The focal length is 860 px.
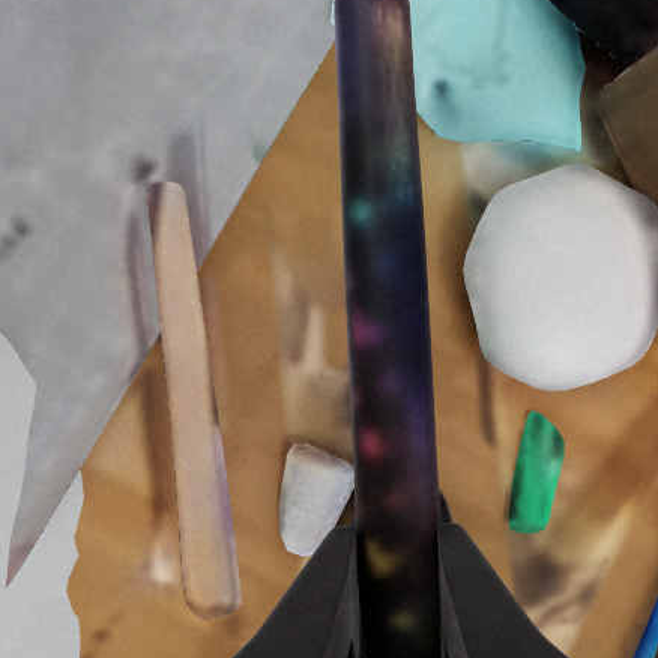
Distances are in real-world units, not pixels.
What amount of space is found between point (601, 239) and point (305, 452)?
0.087 m

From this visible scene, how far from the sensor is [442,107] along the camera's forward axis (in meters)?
0.219

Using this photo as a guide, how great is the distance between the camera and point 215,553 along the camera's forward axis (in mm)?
194

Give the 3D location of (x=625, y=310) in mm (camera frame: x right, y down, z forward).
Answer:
(72, -5, 205)

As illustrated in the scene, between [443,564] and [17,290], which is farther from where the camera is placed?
[17,290]

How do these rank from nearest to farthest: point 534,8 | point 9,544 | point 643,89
point 9,544 < point 643,89 < point 534,8

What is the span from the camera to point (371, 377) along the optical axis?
11.3 cm

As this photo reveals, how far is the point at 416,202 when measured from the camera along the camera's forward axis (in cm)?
11.9

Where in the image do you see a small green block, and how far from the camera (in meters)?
[538, 467], 0.211 meters

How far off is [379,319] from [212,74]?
4.58 inches

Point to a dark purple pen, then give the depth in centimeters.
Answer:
(388, 199), 11.7 centimeters

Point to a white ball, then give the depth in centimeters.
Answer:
[580, 308], 20.2 centimeters

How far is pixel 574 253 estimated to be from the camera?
0.202 m

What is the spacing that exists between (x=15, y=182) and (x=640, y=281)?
0.146 metres

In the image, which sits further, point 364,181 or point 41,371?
point 41,371

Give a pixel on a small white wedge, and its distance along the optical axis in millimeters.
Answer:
(305, 505), 196 millimeters

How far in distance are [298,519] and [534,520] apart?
0.059m

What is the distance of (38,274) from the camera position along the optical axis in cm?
19.4

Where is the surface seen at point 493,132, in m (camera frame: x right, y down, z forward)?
(0.042, -0.050, 0.221)

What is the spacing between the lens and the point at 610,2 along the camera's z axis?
0.216 meters

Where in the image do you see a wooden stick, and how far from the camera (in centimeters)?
[184, 376], 19.7 centimeters

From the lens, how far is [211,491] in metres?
0.196
